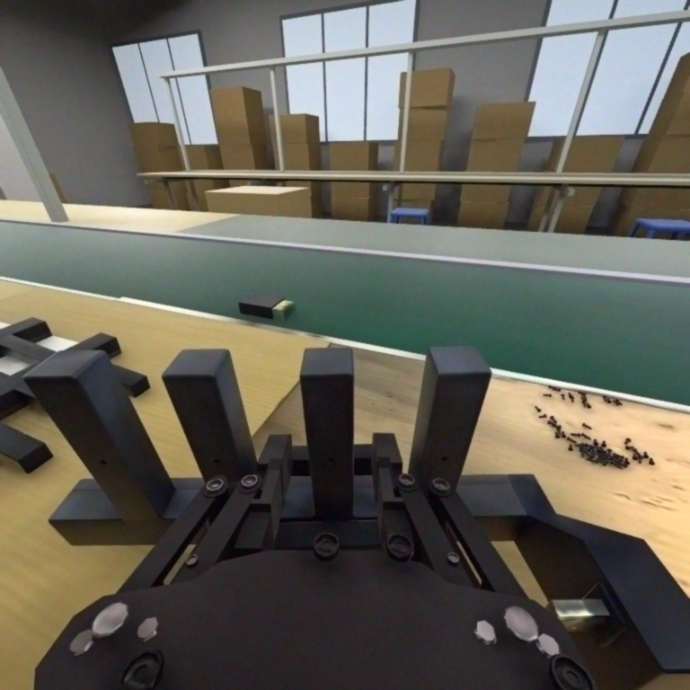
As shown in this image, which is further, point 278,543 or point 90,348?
point 90,348

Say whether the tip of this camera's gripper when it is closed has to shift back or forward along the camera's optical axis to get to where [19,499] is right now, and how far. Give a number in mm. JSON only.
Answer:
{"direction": "forward", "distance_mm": 70}

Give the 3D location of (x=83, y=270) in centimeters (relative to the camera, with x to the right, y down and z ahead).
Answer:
(-50.9, -14.4, 60.4)

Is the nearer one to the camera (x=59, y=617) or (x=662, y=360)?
(x=59, y=617)

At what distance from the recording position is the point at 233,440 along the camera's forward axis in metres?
0.11

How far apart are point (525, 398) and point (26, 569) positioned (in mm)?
350

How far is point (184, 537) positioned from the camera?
0.252 feet

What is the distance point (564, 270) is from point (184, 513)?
2.182 feet

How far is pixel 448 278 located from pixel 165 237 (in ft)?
2.46

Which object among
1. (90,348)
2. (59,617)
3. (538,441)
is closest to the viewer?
(59,617)

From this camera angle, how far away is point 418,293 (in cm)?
49.3

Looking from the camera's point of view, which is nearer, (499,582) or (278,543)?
(499,582)

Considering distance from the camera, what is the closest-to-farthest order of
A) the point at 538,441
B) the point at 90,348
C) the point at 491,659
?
the point at 491,659
the point at 538,441
the point at 90,348

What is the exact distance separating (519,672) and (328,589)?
3.4 cm

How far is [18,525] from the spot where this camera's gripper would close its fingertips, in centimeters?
20.2

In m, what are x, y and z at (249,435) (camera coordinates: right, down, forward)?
(-0.038, 0.036, 0.122)

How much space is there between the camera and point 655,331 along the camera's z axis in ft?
1.25

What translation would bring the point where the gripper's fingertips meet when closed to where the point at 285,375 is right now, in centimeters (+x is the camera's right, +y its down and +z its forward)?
(-5.2, -1.2, 17.5)

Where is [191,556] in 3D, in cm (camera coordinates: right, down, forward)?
(-3.5, 4.8, 7.1)

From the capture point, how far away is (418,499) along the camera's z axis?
8.8 centimetres

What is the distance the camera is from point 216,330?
378 mm

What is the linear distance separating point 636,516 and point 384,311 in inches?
12.44

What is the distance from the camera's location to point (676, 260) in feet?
2.01

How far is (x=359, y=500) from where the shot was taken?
138 mm

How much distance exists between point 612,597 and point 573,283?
1.837ft

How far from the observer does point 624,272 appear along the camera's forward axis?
543 millimetres

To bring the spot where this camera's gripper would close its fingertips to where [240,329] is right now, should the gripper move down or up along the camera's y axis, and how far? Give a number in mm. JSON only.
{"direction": "up", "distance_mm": 61}
